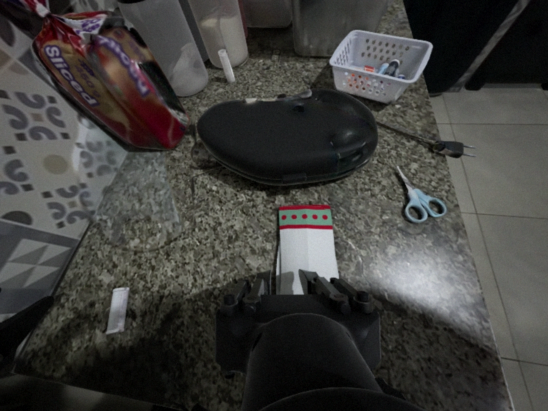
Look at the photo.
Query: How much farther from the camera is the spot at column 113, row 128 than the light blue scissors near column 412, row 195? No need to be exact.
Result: About 6 cm.
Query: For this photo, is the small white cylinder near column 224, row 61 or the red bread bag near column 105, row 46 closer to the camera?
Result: The red bread bag.
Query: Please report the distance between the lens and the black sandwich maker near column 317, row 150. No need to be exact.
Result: About 25 cm.
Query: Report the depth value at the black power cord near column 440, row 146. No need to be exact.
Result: About 30 cm.
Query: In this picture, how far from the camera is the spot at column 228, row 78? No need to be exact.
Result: About 44 cm.
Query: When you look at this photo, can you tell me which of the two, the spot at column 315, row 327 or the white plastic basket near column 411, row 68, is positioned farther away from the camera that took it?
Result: The white plastic basket near column 411, row 68.
